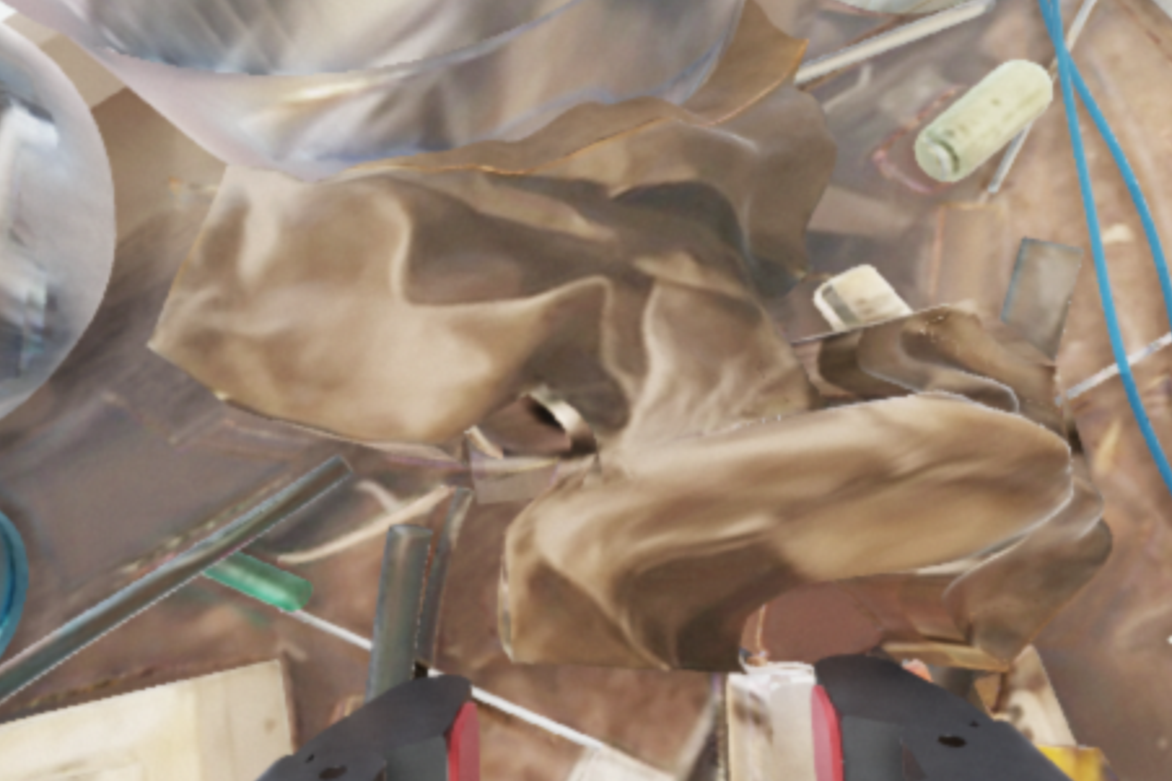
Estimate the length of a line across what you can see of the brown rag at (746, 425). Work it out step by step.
Real size ≈ 25.8 cm
Edge pixels: (431, 153), (1016, 658)
Apparent size = √((1016 - 431)² + (658 - 153)²) = 773 px
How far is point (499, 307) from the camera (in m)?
0.21
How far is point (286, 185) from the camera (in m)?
0.23
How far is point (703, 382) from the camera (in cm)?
19.2
